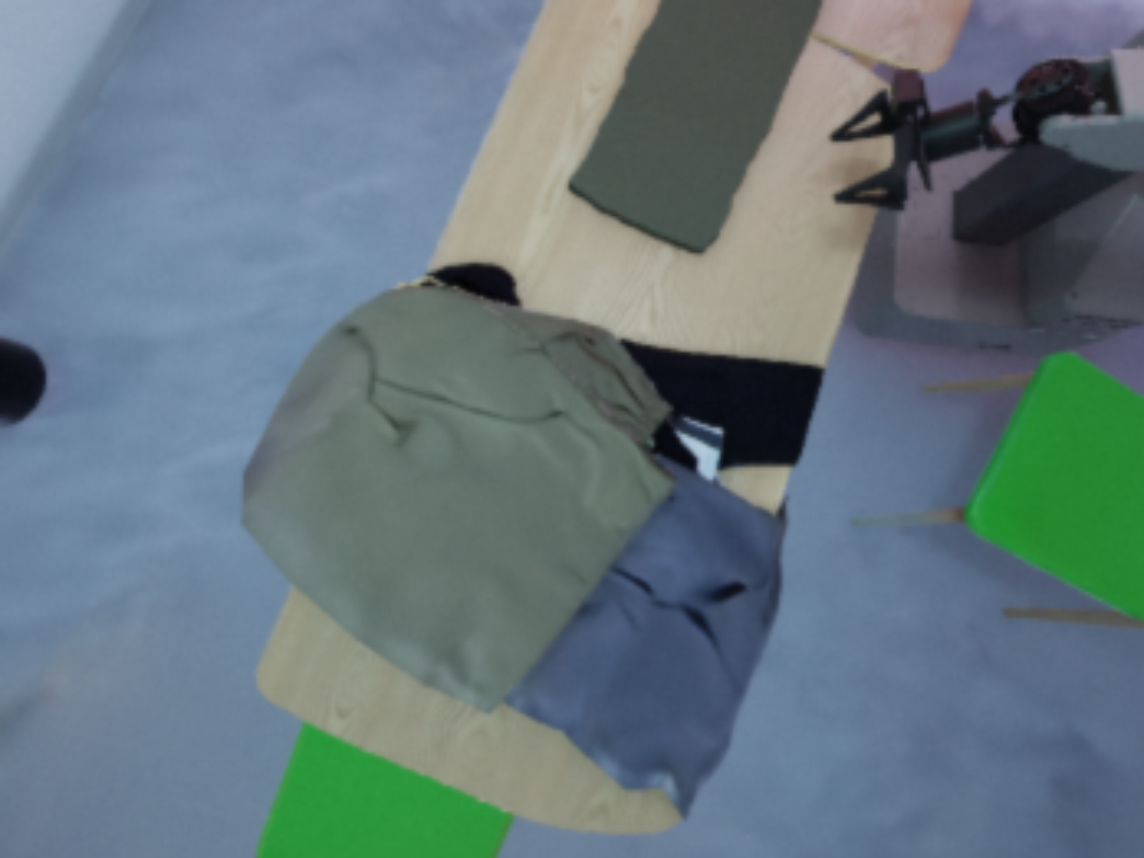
What does the olive green jacket located at x=527, y=422 measure across? No need to be exact. Write numbers in words.

nineteen inches

Checking: how far is the gray blue trousers located at x=715, y=583 from my camera right now? No need to be exact. Write numbers in words.

thirty-three inches

Tell me the distance from the camera to the black cloth located at x=708, y=382. No need to be exact. Write numbers in words.

thirty-seven inches

